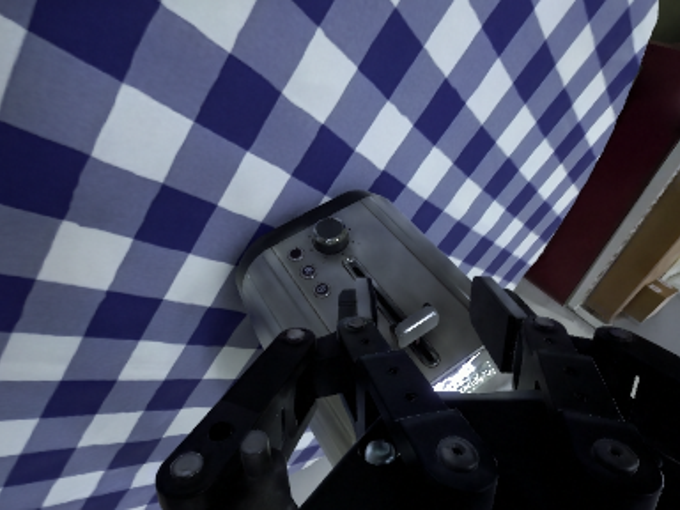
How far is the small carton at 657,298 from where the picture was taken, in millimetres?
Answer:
Roughly 1012 mm.
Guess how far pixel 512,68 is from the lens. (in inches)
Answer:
That's 13.8 in.
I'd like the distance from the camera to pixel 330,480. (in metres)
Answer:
I'd estimate 0.071 m.
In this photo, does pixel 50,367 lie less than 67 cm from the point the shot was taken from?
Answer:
Yep.
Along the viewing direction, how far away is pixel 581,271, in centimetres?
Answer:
I'd estimate 108.6 cm.
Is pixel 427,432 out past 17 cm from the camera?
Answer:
Nope.
